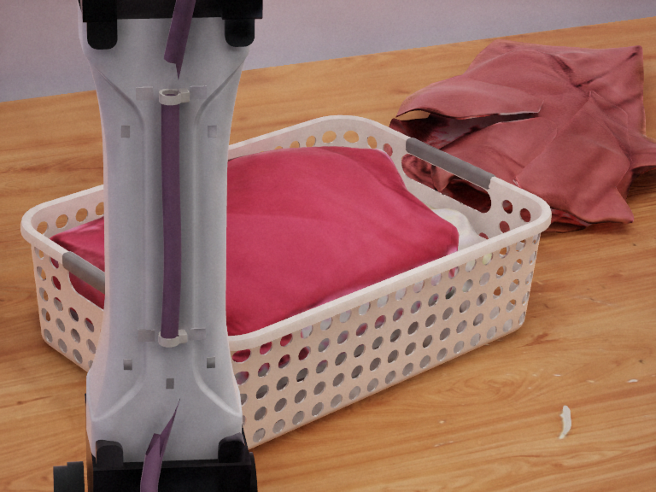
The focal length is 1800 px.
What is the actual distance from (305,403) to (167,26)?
424mm

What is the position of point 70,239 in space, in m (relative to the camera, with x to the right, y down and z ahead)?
(-0.159, -0.004, 1.109)

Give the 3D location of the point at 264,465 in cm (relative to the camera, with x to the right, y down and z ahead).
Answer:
(-3.6, 12.5, 102.8)

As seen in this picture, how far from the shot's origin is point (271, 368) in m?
1.016

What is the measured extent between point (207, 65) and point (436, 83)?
33.45 inches

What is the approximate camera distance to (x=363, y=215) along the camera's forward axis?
3.642 feet

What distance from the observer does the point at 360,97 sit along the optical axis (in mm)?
1528

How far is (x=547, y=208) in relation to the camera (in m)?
1.148

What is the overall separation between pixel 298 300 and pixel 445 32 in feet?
2.188

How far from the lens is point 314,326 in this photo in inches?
40.42

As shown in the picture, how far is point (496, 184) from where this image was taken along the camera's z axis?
1.184m

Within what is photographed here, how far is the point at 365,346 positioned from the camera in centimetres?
106.8

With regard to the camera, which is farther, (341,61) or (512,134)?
(341,61)

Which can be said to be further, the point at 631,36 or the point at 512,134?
the point at 631,36

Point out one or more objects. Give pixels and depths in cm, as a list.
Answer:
- white plastic basket (500, 309): 114.8 cm

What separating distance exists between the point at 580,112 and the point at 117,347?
75.5 cm

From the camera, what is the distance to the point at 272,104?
1507 millimetres

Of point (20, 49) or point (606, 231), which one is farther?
point (20, 49)
